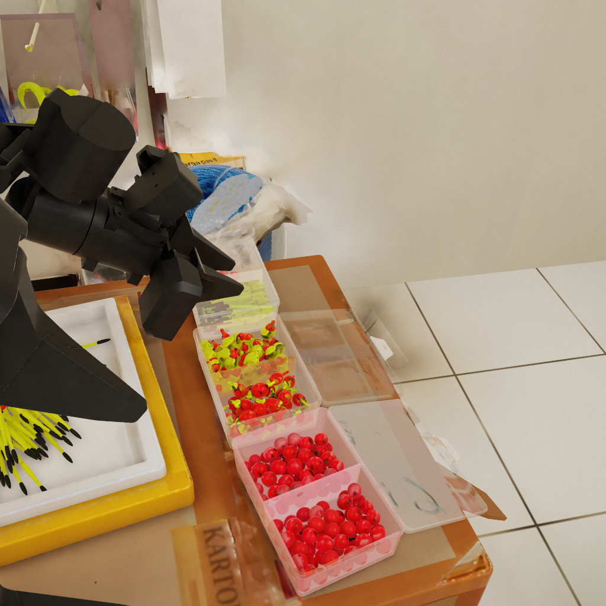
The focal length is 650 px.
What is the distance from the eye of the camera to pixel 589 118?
119.8cm

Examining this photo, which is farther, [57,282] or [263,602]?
[57,282]

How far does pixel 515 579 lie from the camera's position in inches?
34.31

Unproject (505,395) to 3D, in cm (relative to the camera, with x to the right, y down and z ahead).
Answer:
(35.2, 16.0, 112.7)

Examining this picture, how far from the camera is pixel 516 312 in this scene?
130.0 centimetres

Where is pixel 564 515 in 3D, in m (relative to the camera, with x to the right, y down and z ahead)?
(0.382, 0.311, 0.948)

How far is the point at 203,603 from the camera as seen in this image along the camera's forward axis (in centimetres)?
48.4

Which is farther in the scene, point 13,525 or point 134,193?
point 134,193

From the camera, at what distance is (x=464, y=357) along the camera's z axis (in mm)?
1195

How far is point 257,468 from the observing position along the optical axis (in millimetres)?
550

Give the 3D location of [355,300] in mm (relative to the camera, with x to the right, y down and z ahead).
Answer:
(106, -4, 1309)

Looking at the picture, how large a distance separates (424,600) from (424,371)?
678 mm

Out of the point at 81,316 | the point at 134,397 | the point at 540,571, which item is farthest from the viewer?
the point at 540,571

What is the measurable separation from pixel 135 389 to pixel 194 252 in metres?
0.14

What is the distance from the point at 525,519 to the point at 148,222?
0.71 metres

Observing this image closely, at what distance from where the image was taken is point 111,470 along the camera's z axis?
1.788 ft

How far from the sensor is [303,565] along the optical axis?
1.593 feet

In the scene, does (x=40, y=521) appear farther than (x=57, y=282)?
No

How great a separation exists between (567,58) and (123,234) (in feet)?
2.96

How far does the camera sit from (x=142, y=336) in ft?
2.30

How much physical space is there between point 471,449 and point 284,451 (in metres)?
0.56

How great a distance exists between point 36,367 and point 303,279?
559 mm

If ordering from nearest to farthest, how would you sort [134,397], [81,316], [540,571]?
[134,397] < [81,316] < [540,571]
